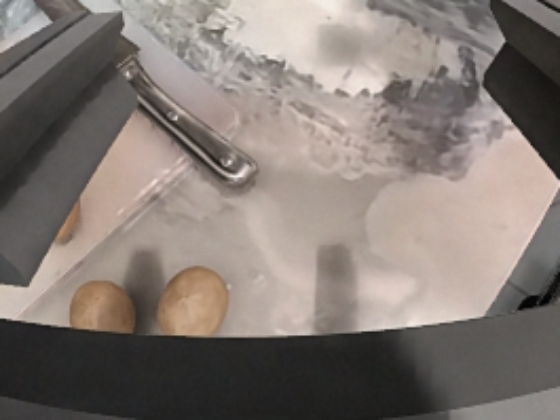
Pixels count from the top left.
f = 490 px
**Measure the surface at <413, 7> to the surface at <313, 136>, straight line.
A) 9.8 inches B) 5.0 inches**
B

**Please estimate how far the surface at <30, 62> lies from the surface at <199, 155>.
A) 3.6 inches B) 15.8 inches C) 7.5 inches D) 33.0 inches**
C

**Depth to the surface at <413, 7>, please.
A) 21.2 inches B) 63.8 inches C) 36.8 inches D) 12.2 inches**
D

